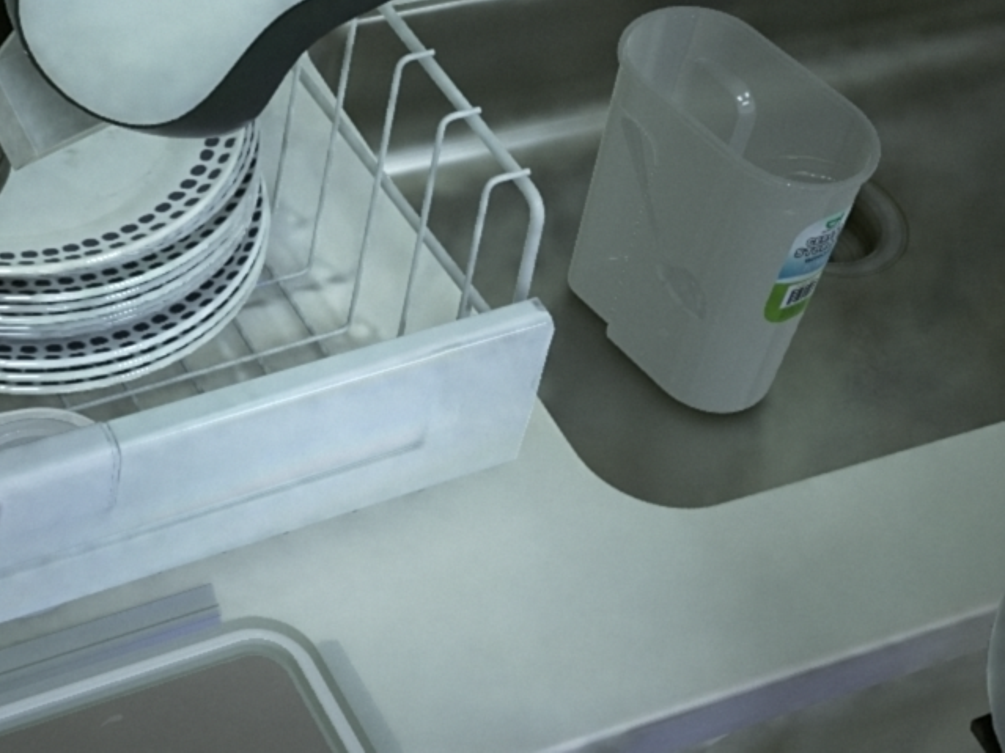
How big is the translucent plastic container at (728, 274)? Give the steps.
Actual size ≈ 21.3 cm
Edges: (626, 354), (776, 45)
Size in pixels = √((776 - 626)² + (354 - 45)²) = 343 px
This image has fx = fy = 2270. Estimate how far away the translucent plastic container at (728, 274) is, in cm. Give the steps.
Depth = focal length · actual size / size in pixels = 2270 · 21.3 / 343 = 141.0 cm
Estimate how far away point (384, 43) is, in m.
1.445
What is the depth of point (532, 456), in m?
1.149
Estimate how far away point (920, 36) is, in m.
1.657
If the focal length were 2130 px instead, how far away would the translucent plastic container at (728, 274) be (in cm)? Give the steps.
Depth = focal length · actual size / size in pixels = 2130 · 21.3 / 343 = 132.3 cm
